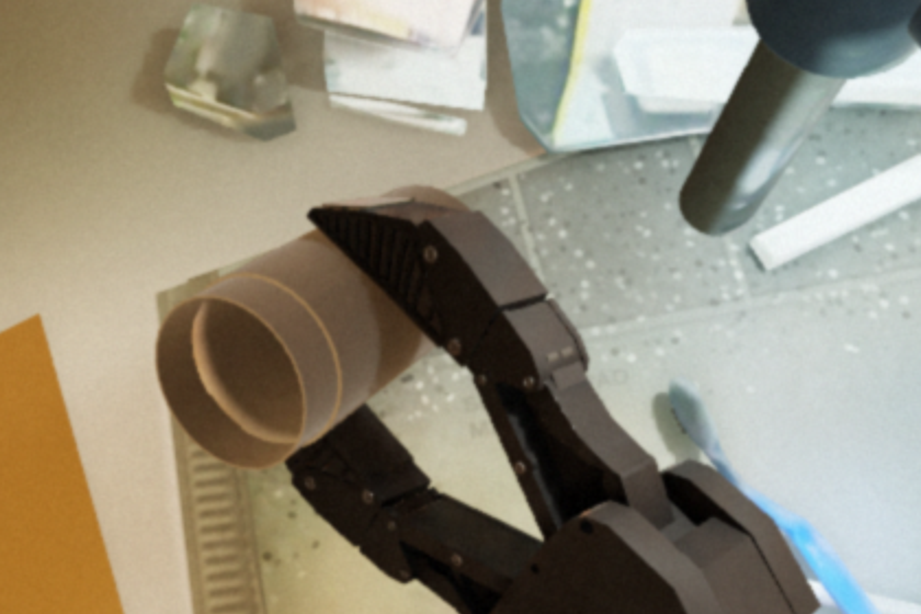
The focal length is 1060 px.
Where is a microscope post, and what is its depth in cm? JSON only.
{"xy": [737, 176], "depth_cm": 40.9}
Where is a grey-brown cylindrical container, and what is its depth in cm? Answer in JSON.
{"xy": [321, 312], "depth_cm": 30.6}
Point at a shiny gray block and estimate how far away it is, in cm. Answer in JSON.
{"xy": [237, 93], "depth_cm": 47.5}
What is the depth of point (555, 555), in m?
0.27
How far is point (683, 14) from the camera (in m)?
0.47
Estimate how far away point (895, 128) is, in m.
0.47
